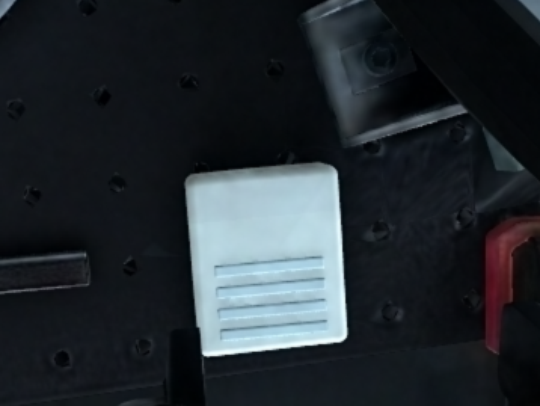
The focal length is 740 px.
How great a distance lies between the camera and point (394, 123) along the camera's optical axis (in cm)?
20.6

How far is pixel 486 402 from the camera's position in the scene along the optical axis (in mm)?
247

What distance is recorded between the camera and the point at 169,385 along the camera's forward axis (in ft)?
0.44

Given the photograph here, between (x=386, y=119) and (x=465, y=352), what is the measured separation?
0.08 m

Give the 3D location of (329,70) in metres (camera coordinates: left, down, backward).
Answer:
(-0.016, -0.037, -0.215)

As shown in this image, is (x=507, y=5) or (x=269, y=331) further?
(x=269, y=331)

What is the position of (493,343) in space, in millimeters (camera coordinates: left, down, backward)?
(-67, 42, -225)

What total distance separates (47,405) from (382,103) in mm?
141

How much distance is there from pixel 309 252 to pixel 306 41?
0.200 feet

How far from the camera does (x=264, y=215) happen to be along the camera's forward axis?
0.656ft

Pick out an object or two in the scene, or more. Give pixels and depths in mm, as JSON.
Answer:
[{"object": "flat bar", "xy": [38, 276], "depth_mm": 210}]

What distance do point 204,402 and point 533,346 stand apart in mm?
70

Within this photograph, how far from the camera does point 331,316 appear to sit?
0.671 ft

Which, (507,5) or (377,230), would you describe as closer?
(507,5)

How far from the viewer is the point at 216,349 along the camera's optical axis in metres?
0.20

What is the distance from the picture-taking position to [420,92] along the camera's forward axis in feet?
0.72

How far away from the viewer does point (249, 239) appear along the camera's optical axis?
0.656 ft
